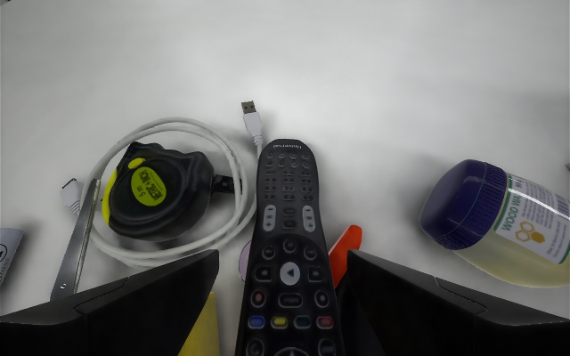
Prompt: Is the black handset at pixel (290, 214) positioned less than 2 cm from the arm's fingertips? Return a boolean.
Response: False

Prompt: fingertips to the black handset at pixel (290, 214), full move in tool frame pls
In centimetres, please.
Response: 0.5 cm to the right, 1.5 cm up, 3.0 cm forward.

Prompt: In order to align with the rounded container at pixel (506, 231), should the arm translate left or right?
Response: Right.

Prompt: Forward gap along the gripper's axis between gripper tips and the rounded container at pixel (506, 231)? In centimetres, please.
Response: 1.9 cm.

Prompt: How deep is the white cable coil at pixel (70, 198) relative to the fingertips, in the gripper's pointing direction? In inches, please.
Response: 2.5 in.

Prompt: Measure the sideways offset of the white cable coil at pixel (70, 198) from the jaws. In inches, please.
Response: 6.9 in to the left.

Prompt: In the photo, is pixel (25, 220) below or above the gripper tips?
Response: Above.

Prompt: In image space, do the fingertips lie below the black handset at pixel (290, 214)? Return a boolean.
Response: True.

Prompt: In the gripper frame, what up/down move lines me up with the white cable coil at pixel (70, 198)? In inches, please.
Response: 0.8 in up.

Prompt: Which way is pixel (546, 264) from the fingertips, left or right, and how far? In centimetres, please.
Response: 14.0 cm to the right.

